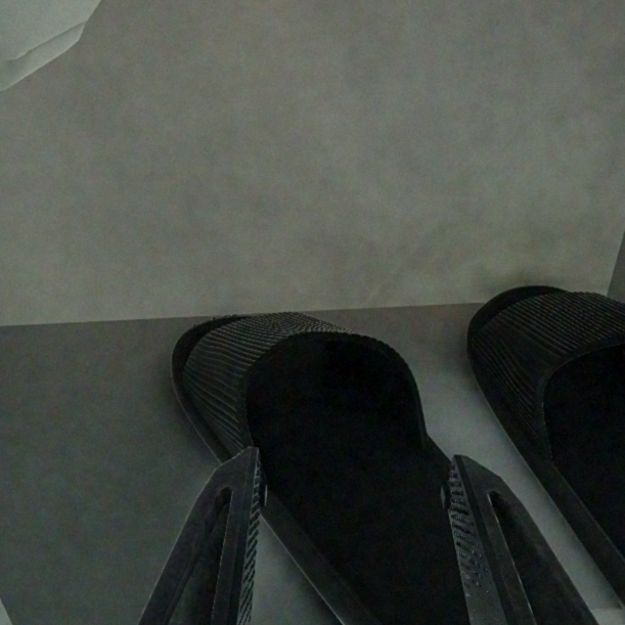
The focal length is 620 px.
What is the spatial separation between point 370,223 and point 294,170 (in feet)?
0.201

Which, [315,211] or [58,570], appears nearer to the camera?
[58,570]

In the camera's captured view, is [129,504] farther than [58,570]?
Yes

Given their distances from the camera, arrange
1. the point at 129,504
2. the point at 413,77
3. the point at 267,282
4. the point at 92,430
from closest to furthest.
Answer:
the point at 129,504 < the point at 92,430 < the point at 413,77 < the point at 267,282

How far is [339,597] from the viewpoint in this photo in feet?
0.748

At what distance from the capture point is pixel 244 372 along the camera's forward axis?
0.272m

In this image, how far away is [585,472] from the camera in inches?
11.36

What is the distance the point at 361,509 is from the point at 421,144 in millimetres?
223

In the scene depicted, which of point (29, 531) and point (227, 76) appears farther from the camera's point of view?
point (227, 76)

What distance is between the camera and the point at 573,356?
0.955 feet

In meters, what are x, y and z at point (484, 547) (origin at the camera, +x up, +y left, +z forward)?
(-0.031, -0.023, 0.081)

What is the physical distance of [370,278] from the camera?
0.426m

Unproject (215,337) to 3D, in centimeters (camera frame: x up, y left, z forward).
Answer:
(-1.3, 5.1, 32.8)

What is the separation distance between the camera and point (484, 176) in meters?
0.394

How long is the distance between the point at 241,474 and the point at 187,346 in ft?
0.936

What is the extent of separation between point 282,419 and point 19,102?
23.0cm

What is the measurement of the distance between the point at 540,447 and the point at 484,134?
19.3cm

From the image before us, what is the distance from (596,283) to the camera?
0.442 m

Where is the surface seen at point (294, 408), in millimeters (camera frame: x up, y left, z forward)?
(-51, 10, 331)

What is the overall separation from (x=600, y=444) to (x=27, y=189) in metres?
0.351

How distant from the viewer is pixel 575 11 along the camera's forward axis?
13.69 inches

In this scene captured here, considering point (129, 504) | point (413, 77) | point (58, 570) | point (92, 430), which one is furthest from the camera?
point (413, 77)

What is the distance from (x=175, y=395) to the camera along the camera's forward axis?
357 mm
